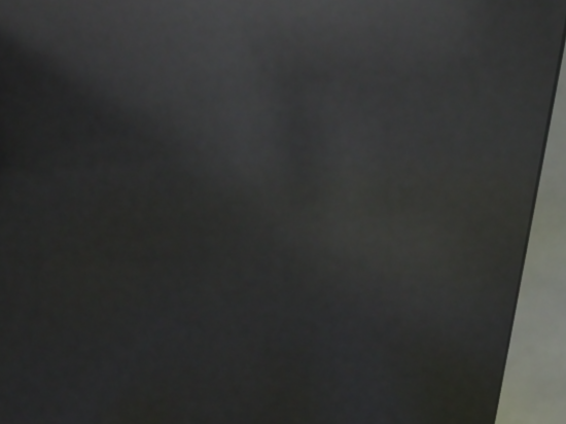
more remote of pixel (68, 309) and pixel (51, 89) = pixel (68, 309)
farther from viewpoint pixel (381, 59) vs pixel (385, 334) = pixel (385, 334)
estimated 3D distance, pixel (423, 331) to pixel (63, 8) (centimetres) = 22.1
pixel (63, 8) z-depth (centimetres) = 25.8
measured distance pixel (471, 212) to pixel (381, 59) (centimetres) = 8.5
